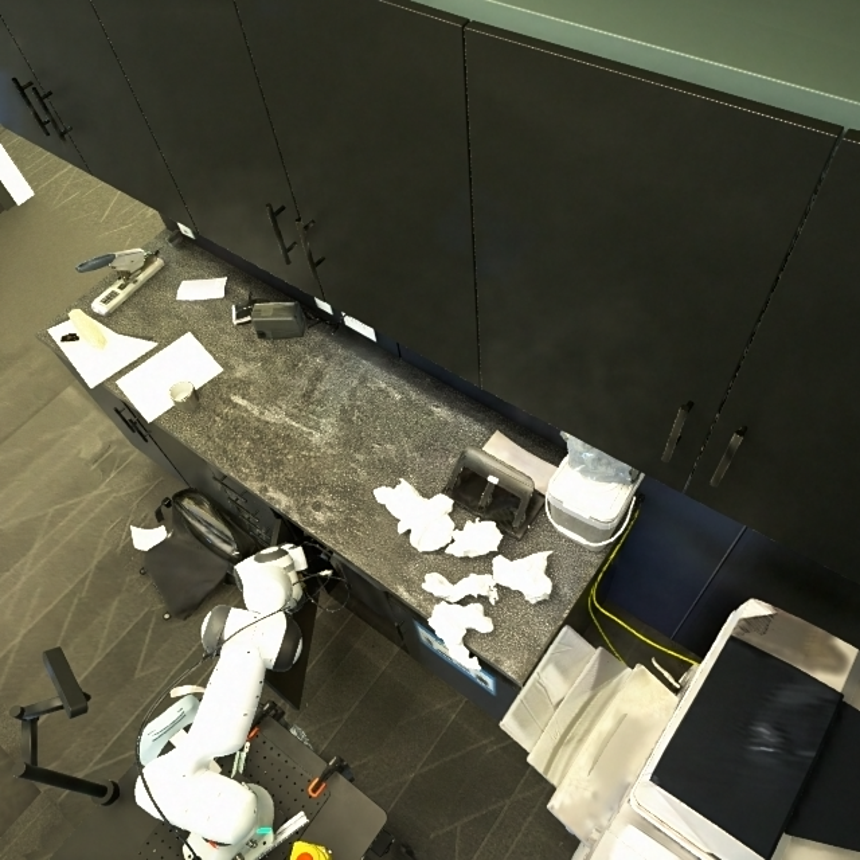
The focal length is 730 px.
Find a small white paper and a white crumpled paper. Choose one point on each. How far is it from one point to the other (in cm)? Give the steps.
Small white paper: at (219, 286), depth ≈ 260.6 cm
White crumpled paper: at (438, 527), depth ≈ 201.3 cm
Gap across the image ≈ 109.6 cm
Depth gap = 260.6 - 201.3 = 59.3 cm
Straight-line distance = √(gap across the image² + depth gap²) = √(109.6² + 59.3²) = 124.6 cm
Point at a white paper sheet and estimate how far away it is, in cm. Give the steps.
Position in the image: (186, 366)
Edges: (131, 402), (205, 350)
Size in pixels = √((205 - 131)² + (402 - 350)²) = 90 px
Real size ≈ 29.2 cm
Distance from the camera = focal length · real size / size in pixels = 730 · 29.2 / 90 = 236.8 cm
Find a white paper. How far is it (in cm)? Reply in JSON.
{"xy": [102, 368], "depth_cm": 247.6}
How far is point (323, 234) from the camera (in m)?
1.447
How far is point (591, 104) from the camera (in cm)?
84.6
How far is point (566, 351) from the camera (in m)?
1.228
